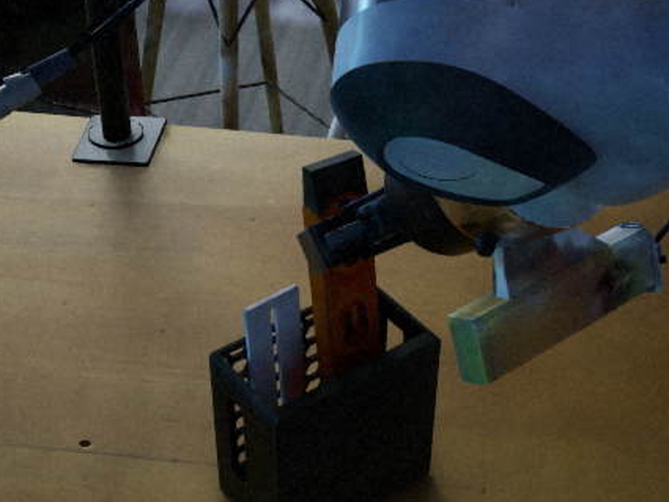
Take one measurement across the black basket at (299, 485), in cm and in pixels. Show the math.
Physical size ≈ 18.4 cm
Opposite edges: (218, 471), (440, 340)
Size in the image = √((440 - 218)² + (471 - 340)²) = 258 px
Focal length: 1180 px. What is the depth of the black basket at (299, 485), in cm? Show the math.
Distance = focal length × physical size / size in the image = 1180 × 18.4 / 258 = 84.2 cm
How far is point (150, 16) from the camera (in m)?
2.284
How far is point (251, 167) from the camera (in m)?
1.177
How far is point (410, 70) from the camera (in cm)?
44.4
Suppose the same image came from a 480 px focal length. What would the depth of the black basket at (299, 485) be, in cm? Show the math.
Distance = focal length × physical size / size in the image = 480 × 18.4 / 258 = 34.2 cm
